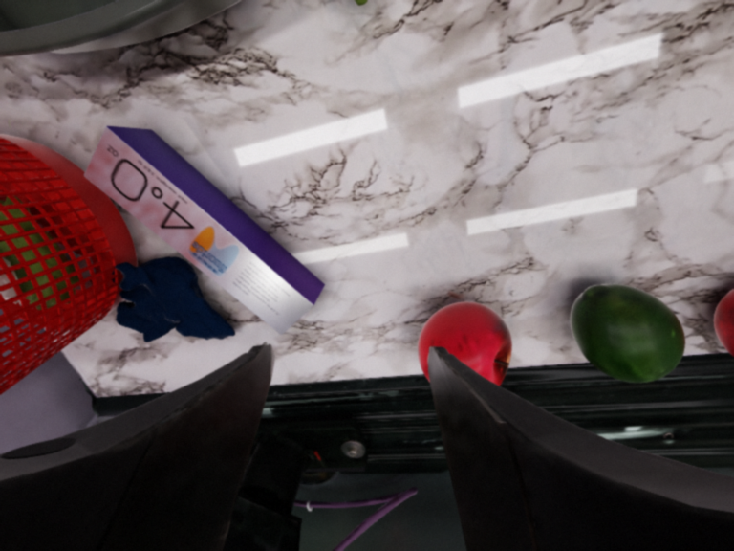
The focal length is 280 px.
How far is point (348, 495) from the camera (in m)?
0.408
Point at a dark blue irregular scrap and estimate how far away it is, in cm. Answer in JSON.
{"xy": [177, 301], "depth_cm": 27.3}
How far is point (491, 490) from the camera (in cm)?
6.8
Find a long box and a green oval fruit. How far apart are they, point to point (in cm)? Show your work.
Long box: at (149, 169), depth ≈ 20.2 cm
Green oval fruit: at (648, 343), depth ≈ 19.3 cm
Difference across the image ≈ 36.8 cm
Depth difference = 20.2 − 19.3 = 0.9 cm
Total distance = √(difference across the image² + depth difference²) = √(36.8² + 0.9²) = 36.8 cm
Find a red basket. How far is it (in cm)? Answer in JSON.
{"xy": [53, 194], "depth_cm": 25.8}
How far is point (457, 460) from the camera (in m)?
0.092
